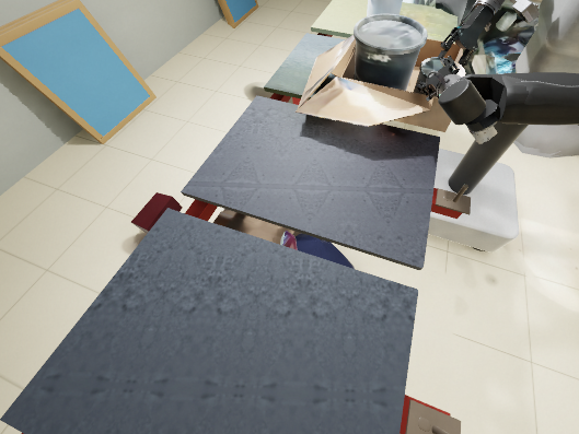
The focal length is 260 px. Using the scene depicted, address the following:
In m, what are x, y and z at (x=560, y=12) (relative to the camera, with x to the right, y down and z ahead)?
(0.682, -0.512, 0.489)

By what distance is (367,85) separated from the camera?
65.6 centimetres

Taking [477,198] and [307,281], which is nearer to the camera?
[307,281]

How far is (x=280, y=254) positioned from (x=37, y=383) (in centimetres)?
44.1

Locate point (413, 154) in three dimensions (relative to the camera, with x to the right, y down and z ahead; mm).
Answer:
(348, -176, 666)

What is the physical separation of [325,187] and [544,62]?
73.8 cm

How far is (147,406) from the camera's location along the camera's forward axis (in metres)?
0.518

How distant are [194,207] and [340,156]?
1.357ft

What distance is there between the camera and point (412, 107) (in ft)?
2.016

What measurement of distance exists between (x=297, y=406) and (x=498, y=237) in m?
1.210

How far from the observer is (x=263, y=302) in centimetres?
55.9

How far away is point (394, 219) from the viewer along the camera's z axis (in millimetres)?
592

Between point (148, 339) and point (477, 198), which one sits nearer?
point (148, 339)

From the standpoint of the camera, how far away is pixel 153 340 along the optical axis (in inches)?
22.10

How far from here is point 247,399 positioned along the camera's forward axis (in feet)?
1.628

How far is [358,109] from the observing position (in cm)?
65.3
